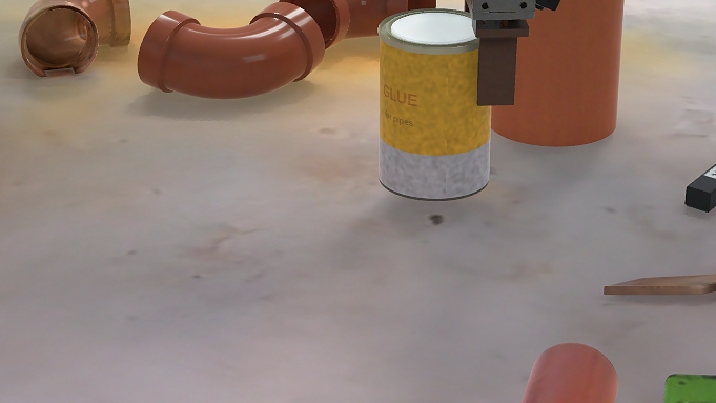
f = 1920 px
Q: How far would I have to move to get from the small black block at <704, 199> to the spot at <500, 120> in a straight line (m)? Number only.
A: 0.21
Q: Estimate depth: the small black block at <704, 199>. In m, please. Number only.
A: 1.46
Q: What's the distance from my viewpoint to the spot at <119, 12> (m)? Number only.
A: 1.75
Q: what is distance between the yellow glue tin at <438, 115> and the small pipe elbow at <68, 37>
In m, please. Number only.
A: 0.52
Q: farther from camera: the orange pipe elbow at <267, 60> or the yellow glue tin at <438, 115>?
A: orange pipe elbow
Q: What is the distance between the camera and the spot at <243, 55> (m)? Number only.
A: 1.63
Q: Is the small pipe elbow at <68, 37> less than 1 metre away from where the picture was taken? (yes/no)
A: No.
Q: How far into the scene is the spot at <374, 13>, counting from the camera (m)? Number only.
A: 1.76
